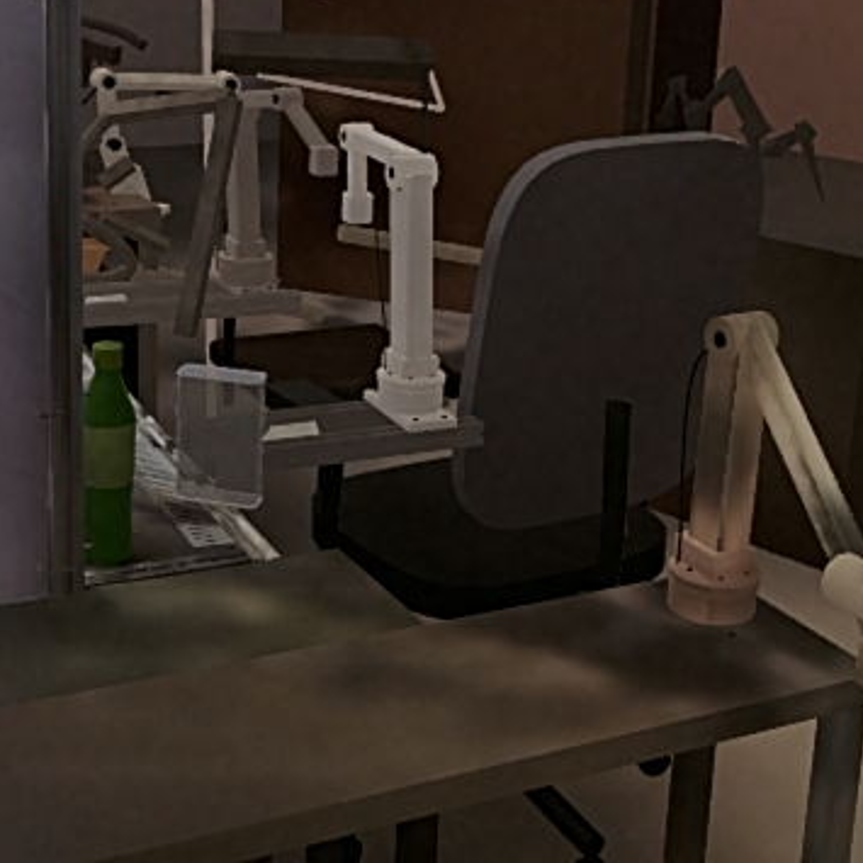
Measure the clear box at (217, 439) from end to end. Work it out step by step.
True size ≈ 15.8 cm
Edges: (215, 505), (220, 367)
Size in pixels = √((220 - 215)² + (505 - 367)²) = 138 px
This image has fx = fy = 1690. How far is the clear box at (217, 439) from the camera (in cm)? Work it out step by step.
Depth = focal length · true size / size in pixels = 1690 · 15.8 / 138 = 193.5 cm
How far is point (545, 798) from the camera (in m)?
2.526
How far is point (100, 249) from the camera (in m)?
3.164
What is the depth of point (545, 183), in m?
2.122
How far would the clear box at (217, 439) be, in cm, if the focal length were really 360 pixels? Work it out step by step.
Depth = focal length · true size / size in pixels = 360 · 15.8 / 138 = 41.2 cm
